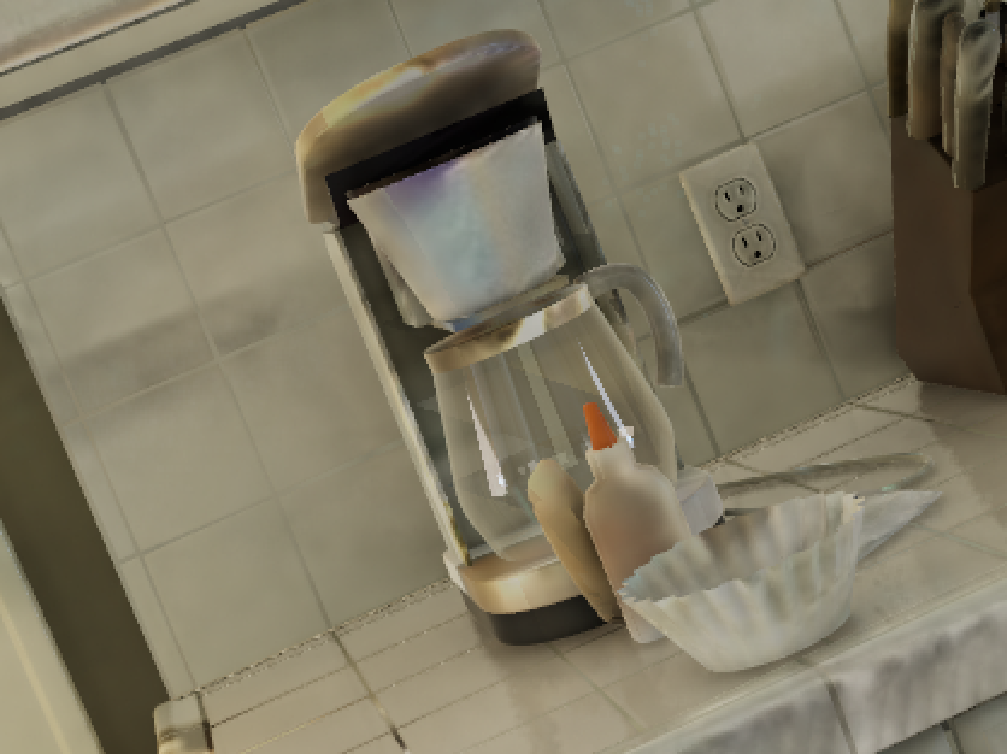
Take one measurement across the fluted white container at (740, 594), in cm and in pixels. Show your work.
True size ≈ 11.8 cm
Endpoints: (657, 629), (859, 545)
Size in pixels = √((859 − 657)² + (629 − 545)²) = 219 px
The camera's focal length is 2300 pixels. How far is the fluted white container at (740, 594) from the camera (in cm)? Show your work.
Distance from the camera = focal length × true size ÷ size in pixels = 2300 × 11.8 ÷ 219 = 123.9 cm
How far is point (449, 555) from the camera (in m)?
1.602
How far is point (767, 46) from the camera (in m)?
1.799
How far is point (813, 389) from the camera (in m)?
1.818
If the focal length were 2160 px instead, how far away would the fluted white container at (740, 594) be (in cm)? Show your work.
Distance from the camera = focal length × true size ÷ size in pixels = 2160 × 11.8 ÷ 219 = 116.4 cm
